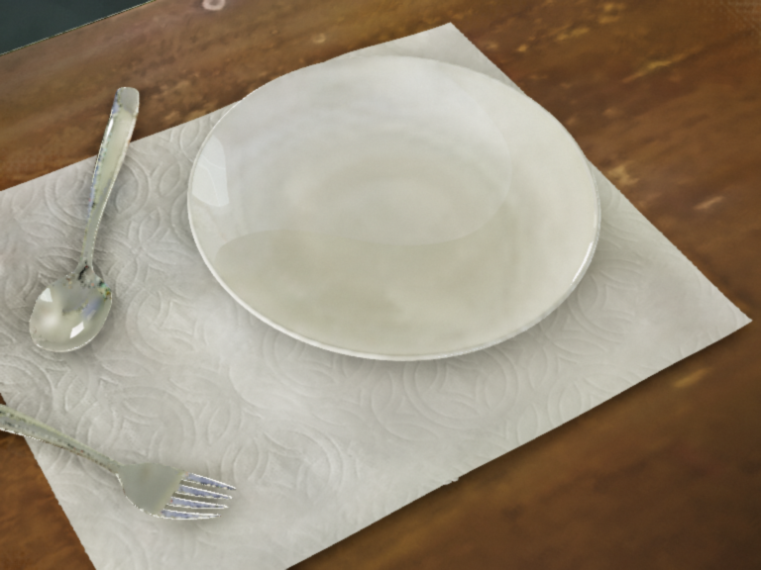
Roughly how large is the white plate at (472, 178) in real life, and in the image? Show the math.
Physical size ≈ 22.0 cm
Edge pixels: (188, 208), (600, 208)
Size in pixels = 600 − 188 = 412 px
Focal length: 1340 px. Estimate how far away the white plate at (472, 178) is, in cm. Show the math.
Distance from the camera = focal length × physical size / size in pixels = 1340 × 22.0 / 412 = 71.6 cm
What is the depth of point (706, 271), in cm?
73.0
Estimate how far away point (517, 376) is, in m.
0.68
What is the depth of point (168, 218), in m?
0.73
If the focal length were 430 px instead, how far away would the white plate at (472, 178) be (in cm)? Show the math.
Distance from the camera = focal length × physical size / size in pixels = 430 × 22.0 / 412 = 23.0 cm
